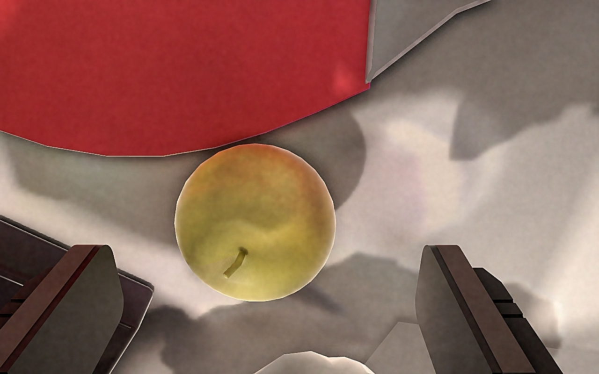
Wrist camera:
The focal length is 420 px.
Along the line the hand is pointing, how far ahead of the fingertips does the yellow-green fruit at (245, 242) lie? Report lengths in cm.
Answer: 0.9 centimeters.
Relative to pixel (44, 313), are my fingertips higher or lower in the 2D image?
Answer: Higher.
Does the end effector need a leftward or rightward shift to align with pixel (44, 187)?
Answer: Left.
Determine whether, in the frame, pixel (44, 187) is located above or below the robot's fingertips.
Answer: Above.
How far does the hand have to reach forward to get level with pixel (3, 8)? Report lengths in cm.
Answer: 4.3 centimeters.
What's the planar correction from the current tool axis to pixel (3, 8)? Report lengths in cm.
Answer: Left by 7.4 centimeters, then up by 5.7 centimeters.
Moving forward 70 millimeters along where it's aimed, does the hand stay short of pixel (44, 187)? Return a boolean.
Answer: False
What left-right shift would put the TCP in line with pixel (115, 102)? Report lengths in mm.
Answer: Left by 48 millimeters.
